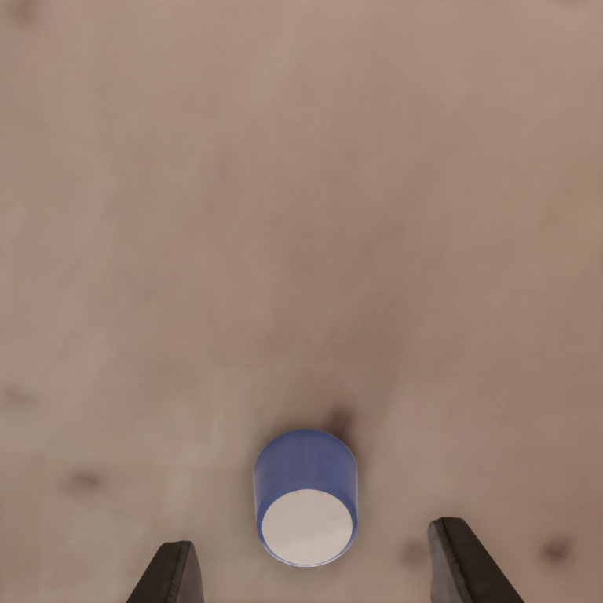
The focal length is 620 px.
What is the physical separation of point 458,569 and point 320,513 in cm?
2.6

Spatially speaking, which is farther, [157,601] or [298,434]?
[298,434]

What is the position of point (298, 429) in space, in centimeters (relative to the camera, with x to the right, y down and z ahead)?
(-0.1, 2.4, 11.4)

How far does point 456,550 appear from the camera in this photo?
0.288ft

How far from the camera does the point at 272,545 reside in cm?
10.4

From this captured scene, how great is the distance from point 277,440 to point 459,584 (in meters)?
0.04

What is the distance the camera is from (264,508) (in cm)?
10.2

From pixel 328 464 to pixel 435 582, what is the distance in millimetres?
25

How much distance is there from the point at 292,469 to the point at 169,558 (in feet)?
0.08

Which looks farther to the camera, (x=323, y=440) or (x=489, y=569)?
(x=323, y=440)

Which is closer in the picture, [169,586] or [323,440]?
[169,586]

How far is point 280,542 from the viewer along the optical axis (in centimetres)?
10.4

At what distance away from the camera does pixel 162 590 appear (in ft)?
0.28

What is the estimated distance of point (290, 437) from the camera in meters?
0.11

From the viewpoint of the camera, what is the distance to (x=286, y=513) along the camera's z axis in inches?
4.02

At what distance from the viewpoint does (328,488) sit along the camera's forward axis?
10.1 centimetres

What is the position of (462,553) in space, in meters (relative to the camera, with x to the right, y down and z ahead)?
(0.023, 0.035, 0.087)
